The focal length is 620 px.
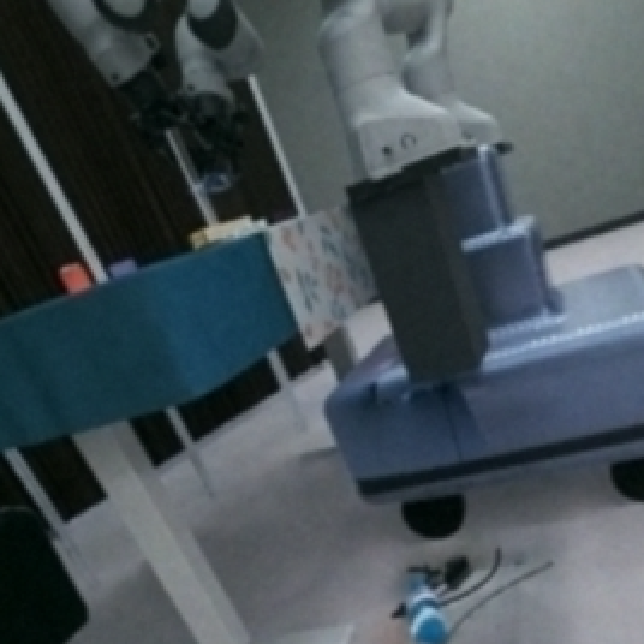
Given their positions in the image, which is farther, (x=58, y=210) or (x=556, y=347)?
(x=58, y=210)

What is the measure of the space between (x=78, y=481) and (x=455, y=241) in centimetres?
138.2

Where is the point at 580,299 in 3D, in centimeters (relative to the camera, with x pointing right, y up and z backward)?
(58.1, 5.4, -136.3)

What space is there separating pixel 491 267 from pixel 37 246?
54.24 inches

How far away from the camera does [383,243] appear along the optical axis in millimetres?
1153

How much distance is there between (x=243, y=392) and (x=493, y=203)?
145.6 cm

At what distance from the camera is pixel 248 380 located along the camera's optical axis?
2.521 m

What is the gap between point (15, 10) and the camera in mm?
2243

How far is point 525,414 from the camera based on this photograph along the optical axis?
1158 mm

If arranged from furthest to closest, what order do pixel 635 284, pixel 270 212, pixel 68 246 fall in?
pixel 270 212
pixel 68 246
pixel 635 284

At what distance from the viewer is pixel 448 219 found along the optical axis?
1185 millimetres

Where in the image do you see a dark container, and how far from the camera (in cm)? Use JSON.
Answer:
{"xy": [10, 606], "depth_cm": 150.2}

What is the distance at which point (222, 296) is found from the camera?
954 millimetres

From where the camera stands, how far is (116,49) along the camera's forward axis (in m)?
1.331

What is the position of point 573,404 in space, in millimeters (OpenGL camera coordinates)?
(480, -151, -1121)

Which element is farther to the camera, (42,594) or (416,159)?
(42,594)

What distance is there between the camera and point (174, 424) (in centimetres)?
223.1

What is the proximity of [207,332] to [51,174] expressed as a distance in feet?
4.821
